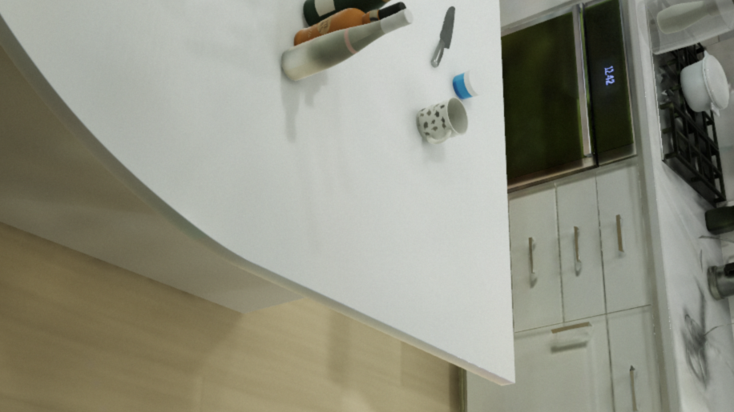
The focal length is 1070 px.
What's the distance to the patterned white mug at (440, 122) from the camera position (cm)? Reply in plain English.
The distance between the lens and the patterned white mug at (440, 122) is 254 centimeters.
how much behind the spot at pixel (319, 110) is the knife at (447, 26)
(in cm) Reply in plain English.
Seen from the camera, the knife at (447, 26) lies further off than the spot at pixel (319, 110) by about 55 centimeters.
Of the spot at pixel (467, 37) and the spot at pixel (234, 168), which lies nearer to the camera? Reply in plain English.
When the spot at pixel (467, 37) and the spot at pixel (234, 168) are compared by distance to the camera, the closer is the spot at pixel (234, 168).
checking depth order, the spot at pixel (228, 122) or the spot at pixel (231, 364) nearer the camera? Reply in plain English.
Between the spot at pixel (228, 122) and the spot at pixel (231, 364), the one closer to the camera is the spot at pixel (228, 122).
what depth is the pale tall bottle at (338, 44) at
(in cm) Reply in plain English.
The pale tall bottle at (338, 44) lies at roughly 213 centimeters from the camera.
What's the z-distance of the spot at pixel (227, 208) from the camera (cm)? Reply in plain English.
The depth of the spot at pixel (227, 208) is 198 centimeters.
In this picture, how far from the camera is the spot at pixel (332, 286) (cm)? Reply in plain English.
The spot at pixel (332, 286) is at a depth of 217 centimeters.
